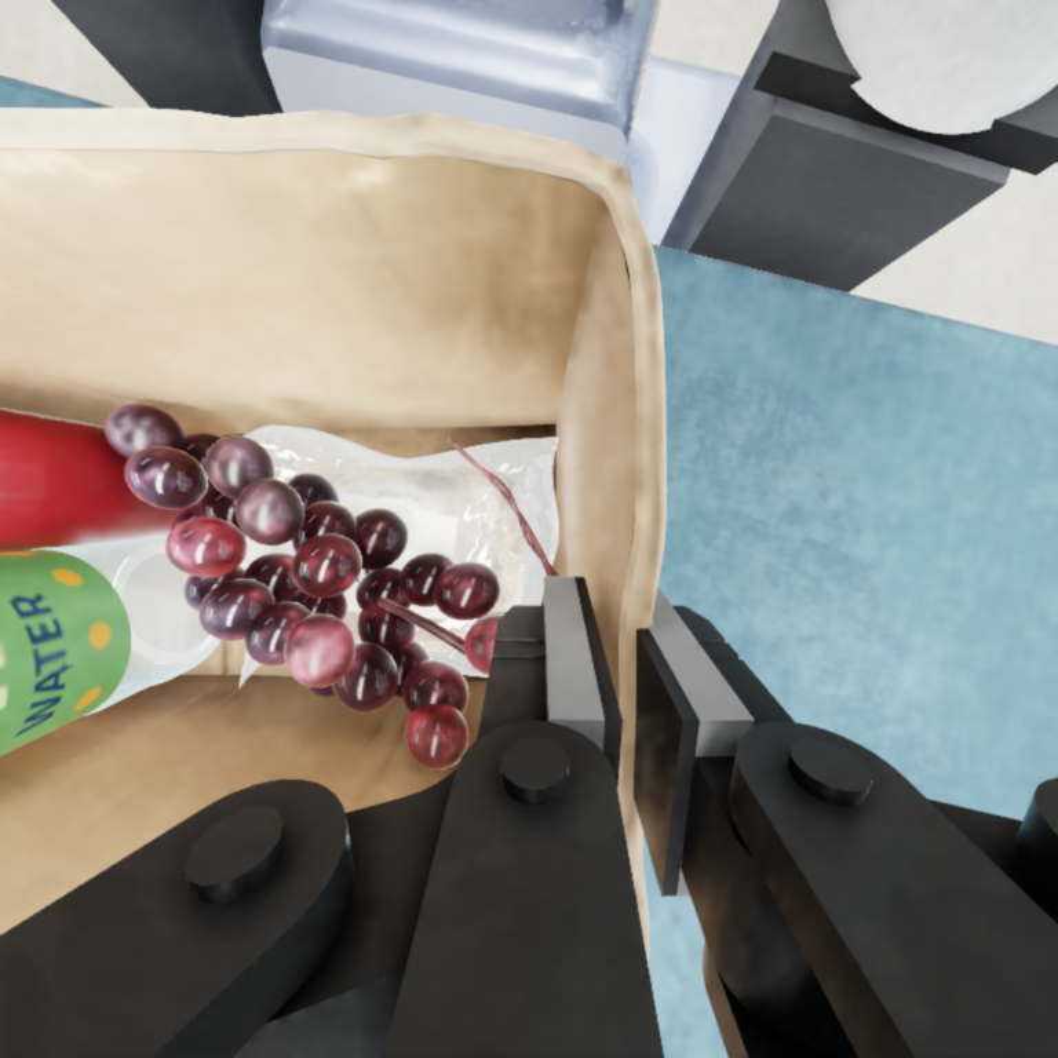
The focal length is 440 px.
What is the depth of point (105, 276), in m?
0.078
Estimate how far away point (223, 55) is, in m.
0.319
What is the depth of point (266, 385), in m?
0.136
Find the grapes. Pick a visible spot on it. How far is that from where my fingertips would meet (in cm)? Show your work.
Where the fingertips would meet: pixel (597, 649), depth ≈ 7.2 cm
Grapes: pixel (232, 486), depth ≈ 12.8 cm
Forward = object depth - fingertip depth = 12.8 - 7.2 = 5.6 cm
Right of the fingertips ≈ -9.8 cm
Down from the fingertips ≈ -3.2 cm
Straight-line distance = sqrt(forward^2 + right^2 + down^2) = sqrt(5.6^2 + (-9.8)^2 + (-3.2)^2) = 11.7 cm
